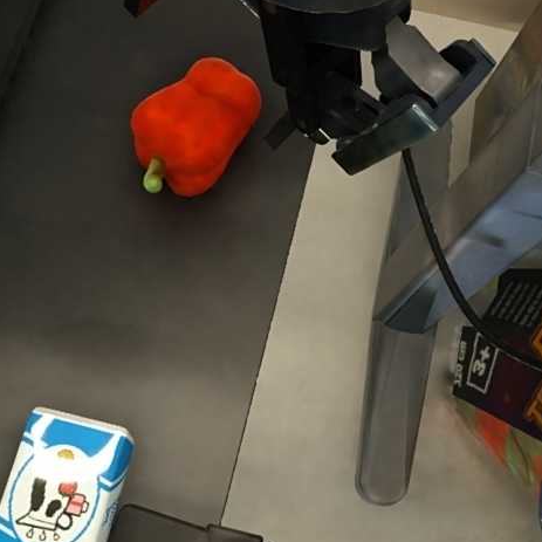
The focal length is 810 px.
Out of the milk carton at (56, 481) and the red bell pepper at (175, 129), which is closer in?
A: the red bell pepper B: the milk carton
B
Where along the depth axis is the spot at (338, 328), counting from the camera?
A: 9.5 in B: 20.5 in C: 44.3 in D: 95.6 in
C
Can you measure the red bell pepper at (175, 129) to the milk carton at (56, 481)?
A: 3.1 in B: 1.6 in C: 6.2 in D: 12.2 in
C
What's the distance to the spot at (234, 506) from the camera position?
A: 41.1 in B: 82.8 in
A
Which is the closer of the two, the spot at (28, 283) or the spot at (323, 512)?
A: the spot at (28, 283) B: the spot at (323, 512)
A
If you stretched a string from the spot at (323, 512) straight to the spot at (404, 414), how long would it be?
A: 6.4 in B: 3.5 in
A
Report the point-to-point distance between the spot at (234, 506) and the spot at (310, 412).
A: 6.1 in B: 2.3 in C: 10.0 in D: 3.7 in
A
